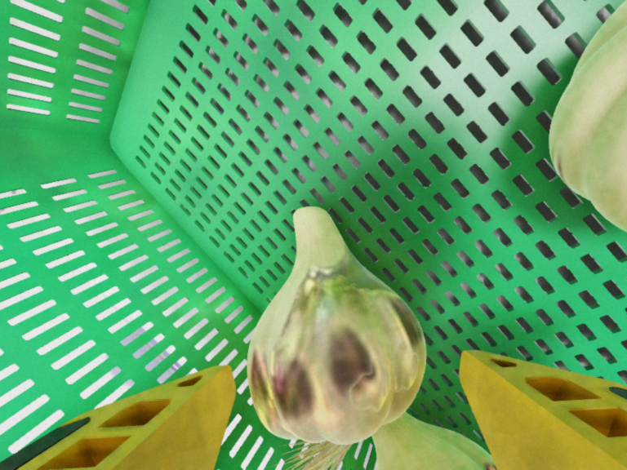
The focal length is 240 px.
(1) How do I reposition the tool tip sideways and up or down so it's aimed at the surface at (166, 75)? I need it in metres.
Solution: 0.081 to the left / 0.110 up
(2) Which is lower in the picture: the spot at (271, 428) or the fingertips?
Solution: the spot at (271, 428)
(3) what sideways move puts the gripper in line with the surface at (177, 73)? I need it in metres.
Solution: 0.075 to the left
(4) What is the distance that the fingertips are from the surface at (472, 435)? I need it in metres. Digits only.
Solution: 0.092
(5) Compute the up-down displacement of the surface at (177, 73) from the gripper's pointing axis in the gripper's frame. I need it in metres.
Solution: 0.110 up
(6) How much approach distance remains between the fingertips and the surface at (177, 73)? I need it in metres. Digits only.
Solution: 0.058
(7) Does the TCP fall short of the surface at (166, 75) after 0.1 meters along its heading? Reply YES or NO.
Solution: NO
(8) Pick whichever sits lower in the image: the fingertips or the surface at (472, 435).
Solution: the surface at (472, 435)
